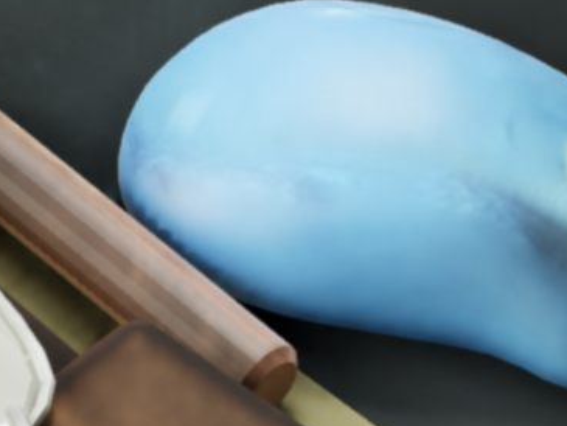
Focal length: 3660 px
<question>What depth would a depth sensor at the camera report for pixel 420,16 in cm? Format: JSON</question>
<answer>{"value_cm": 75.6}</answer>
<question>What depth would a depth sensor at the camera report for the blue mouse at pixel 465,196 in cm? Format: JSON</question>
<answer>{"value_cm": 72.1}</answer>
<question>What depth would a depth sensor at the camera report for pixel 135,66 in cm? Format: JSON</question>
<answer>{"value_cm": 78.5}</answer>
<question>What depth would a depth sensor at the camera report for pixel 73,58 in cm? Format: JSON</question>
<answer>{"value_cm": 78.5}</answer>
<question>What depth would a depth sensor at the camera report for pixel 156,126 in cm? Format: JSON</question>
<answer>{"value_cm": 74.7}</answer>
